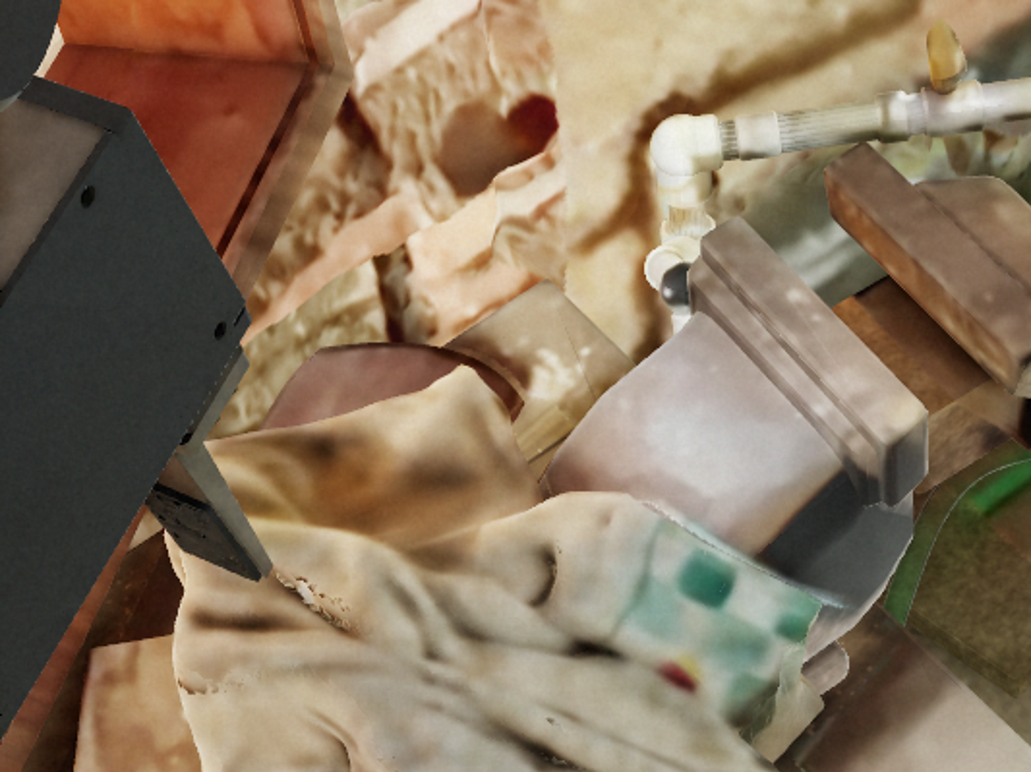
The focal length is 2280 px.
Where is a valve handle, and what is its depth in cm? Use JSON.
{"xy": [941, 57], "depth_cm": 130.7}
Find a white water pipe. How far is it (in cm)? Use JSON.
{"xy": [763, 136], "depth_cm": 132.6}
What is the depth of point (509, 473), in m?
0.70
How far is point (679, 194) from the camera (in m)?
1.35
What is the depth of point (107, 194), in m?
0.44
